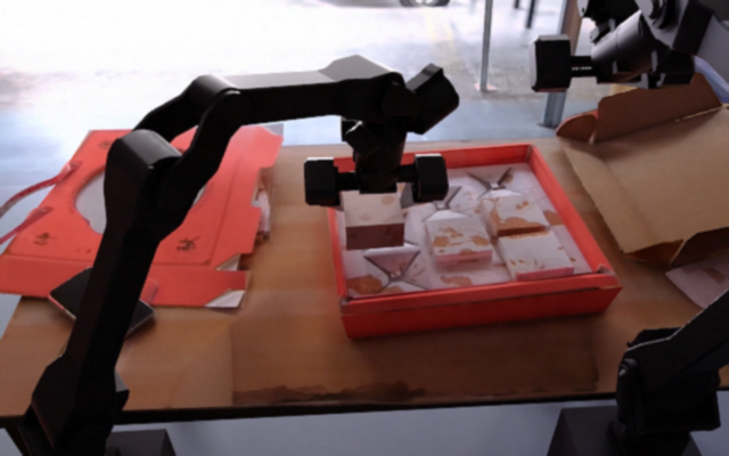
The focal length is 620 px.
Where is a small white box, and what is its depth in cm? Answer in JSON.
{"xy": [467, 238], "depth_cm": 91.3}
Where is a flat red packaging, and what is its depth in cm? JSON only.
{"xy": [31, 188], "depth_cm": 108.6}
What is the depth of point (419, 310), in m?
0.809
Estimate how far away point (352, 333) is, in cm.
83.1
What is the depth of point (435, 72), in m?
0.713
